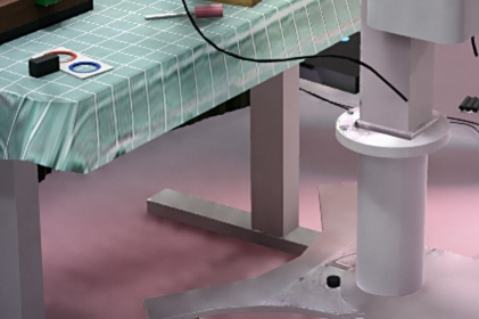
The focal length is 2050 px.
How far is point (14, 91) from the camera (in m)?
3.094
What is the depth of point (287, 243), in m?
4.188
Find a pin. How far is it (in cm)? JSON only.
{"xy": [209, 11], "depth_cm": 337.8}
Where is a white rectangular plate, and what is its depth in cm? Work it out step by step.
Position in the image: (42, 65)
Edges: (28, 61), (109, 65)
Span in the image = √((109 - 28)² + (65 - 61)²) = 81 px
Physical span ≈ 12.7 cm
Distance = focal length · physical span / span in the image = 2050 · 12.7 / 81 = 321.4 cm
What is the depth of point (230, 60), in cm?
333.8
